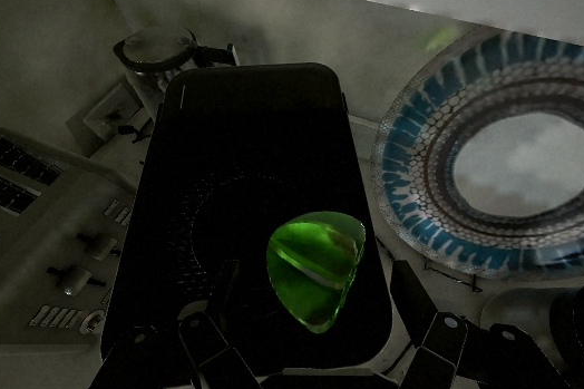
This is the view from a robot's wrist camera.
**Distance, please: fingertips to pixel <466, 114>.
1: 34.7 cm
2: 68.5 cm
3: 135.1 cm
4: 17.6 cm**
1

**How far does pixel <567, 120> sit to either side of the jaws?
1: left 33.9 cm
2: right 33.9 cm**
2

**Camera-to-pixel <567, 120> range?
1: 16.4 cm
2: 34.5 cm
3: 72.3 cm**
2

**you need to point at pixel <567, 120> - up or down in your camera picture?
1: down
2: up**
2

